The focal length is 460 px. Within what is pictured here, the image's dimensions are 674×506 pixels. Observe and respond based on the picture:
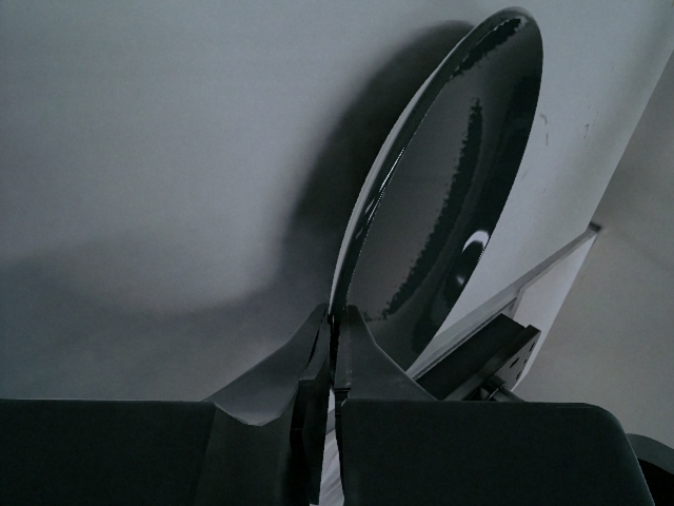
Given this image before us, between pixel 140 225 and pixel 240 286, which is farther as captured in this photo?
pixel 240 286

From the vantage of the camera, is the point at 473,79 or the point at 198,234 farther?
the point at 473,79

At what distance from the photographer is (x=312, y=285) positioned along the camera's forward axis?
6.79 inches

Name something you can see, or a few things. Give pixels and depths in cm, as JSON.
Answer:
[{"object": "black plate", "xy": [395, 249], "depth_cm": 17.8}]

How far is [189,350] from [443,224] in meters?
0.130

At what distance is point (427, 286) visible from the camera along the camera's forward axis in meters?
0.232

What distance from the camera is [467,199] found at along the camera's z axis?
22.9 cm

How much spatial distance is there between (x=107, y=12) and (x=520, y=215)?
27.9 cm

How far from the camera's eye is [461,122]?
0.179m

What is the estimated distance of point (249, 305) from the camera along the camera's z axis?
152 mm

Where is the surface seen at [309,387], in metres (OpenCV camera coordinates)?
(-0.005, 0.026, 0.087)

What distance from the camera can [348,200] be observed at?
0.537ft

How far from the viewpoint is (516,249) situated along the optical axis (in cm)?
33.8

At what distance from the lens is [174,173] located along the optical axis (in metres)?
0.110

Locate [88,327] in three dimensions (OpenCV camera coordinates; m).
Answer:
(-0.061, 0.018, 0.113)

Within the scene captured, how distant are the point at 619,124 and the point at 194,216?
0.390m

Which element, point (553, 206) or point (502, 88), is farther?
point (553, 206)

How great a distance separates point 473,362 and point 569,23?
0.228 metres
